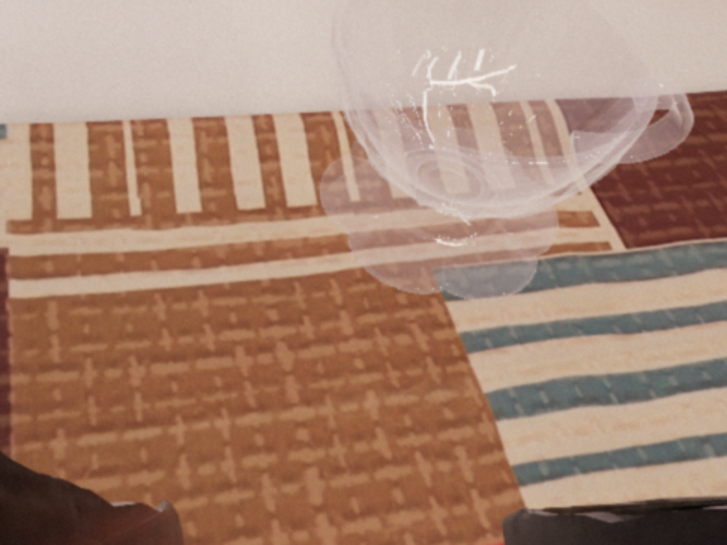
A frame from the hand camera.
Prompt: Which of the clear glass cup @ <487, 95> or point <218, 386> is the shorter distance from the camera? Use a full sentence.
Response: Comparing how far the clear glass cup @ <487, 95> and point <218, 386> are from the camera, the nearer is point <218, 386>.

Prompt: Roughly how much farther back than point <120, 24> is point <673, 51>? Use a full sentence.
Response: In this image, point <673, 51> is behind point <120, 24> by roughly 6.3 centimeters.

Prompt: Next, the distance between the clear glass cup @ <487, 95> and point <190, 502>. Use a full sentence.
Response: The Euclidean distance from the clear glass cup @ <487, 95> to point <190, 502> measures 19.2 centimeters.

